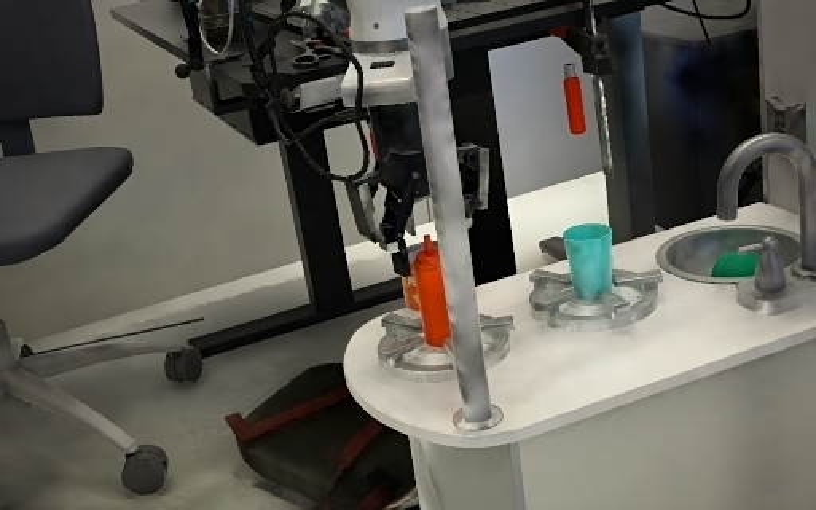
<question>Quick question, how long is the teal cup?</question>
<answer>8.1 cm</answer>
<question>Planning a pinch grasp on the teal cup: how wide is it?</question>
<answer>4.2 cm</answer>
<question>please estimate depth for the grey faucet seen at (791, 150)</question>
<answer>106.2 cm</answer>
